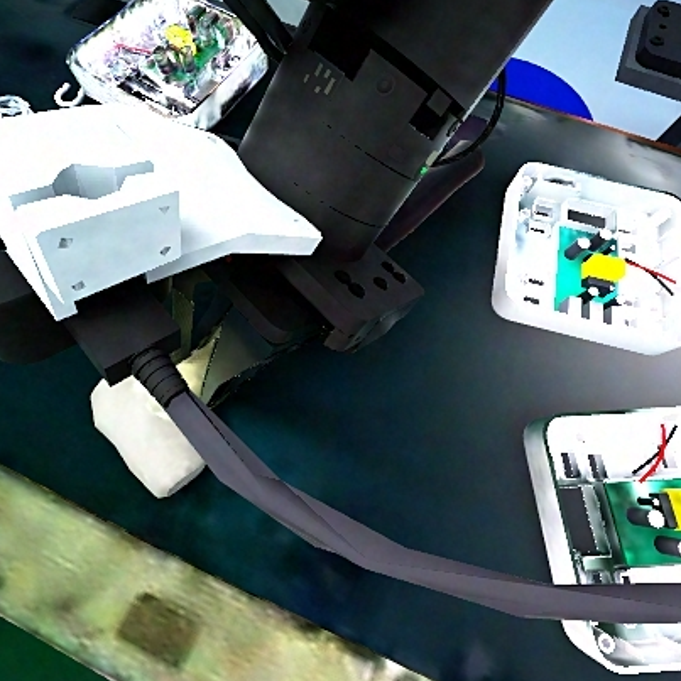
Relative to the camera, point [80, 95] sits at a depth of 26.2 cm.
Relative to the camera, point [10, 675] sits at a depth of 17.6 cm.
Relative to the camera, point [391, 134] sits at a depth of 10.6 cm.
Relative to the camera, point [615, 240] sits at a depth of 23.9 cm.
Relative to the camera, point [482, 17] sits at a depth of 9.2 cm.
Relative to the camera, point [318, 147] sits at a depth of 10.8 cm.
